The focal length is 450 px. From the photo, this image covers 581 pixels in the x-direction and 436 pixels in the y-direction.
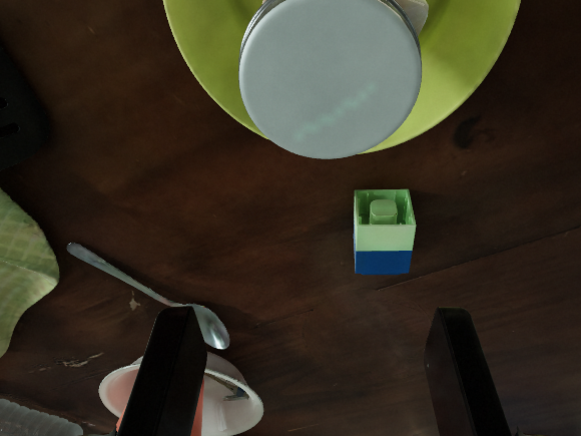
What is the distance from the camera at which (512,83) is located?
0.215 metres

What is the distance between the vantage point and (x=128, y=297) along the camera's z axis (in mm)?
350

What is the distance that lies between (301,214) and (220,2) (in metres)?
0.132

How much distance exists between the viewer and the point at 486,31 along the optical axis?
0.164 metres

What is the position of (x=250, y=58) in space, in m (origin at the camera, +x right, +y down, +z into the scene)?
(-0.009, -0.037, 0.105)

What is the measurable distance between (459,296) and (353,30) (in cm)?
26.9

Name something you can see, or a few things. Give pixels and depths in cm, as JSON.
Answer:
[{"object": "silver spoon", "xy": [211, 321], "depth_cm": 35.4}]

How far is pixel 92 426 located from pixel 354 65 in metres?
0.541

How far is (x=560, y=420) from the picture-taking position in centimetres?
44.6

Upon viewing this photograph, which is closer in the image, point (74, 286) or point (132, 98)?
point (132, 98)

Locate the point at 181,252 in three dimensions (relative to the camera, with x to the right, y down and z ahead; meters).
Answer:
(-0.073, 0.023, 0.312)

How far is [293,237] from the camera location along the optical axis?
29.5 cm

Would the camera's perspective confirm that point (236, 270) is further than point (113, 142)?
Yes

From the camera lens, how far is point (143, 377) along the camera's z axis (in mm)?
84

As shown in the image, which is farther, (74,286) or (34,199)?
(74,286)

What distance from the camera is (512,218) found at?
0.271 meters

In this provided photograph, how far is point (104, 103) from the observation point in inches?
9.45

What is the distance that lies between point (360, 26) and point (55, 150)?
220 mm
